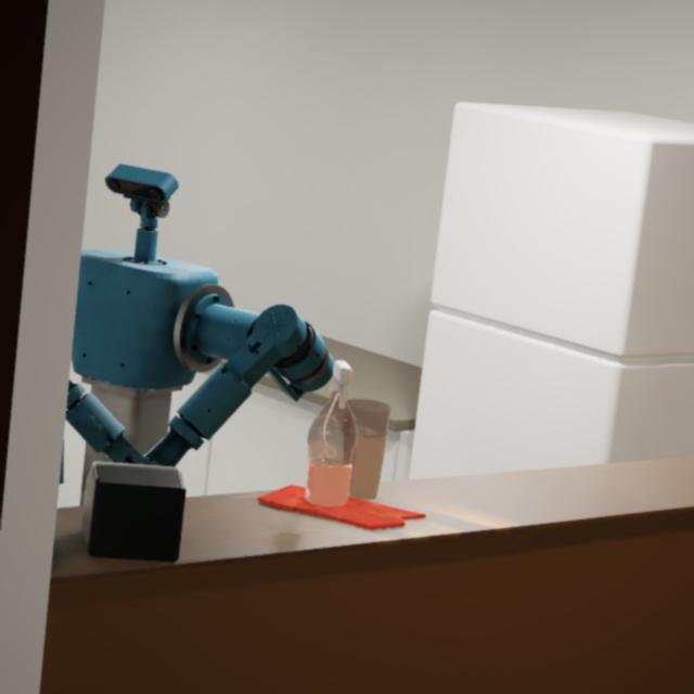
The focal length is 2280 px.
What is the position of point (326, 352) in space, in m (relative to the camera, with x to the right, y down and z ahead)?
(-0.039, 0.011, 4.383)

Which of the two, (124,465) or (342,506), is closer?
(124,465)

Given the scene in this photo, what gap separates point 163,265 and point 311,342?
39.5 centimetres

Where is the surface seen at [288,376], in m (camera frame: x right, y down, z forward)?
(-0.111, 0.057, 4.353)

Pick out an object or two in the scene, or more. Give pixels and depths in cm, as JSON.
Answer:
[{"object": "black box", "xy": [127, 511], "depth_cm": 339.2}, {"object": "spray bottle", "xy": [325, 446], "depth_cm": 380.7}, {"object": "red cloth", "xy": [279, 498], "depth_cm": 384.7}]

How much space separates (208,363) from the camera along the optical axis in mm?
4491

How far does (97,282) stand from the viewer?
4.503 meters

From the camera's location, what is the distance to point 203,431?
4245mm

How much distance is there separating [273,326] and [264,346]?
43 mm

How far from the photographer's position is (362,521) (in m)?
3.768

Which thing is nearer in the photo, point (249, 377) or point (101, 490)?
point (101, 490)

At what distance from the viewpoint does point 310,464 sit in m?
3.834

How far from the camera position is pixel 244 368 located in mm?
4270

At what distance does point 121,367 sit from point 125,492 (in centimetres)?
112.2

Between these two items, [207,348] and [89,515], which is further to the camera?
[207,348]

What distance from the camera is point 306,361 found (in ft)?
14.174

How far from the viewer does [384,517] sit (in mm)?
3806

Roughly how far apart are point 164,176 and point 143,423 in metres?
0.499
